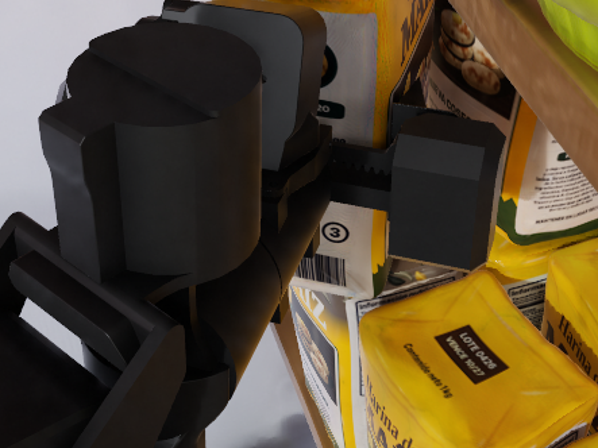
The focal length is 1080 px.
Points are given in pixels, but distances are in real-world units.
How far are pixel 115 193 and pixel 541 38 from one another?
12.5 cm

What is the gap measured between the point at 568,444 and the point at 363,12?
0.689ft

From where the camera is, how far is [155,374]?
31.2 cm

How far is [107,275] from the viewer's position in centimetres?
32.1

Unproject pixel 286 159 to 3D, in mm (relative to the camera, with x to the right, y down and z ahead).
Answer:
(-4, -23, 393)

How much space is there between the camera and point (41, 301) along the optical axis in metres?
0.336

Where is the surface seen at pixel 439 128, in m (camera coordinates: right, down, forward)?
(0.054, -0.037, 0.416)

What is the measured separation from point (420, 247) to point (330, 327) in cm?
16.0

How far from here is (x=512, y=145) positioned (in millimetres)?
511

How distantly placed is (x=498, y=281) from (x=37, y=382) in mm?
302

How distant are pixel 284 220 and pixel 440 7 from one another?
0.579 ft

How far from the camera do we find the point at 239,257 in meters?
0.335

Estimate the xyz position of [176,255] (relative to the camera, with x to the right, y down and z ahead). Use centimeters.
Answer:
(-3.6, 0.9, 32.0)

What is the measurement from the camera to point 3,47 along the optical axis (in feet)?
2.485

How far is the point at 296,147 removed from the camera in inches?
15.53

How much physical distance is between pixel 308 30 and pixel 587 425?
235mm

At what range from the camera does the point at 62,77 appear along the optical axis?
0.788m

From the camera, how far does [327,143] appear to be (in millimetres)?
414
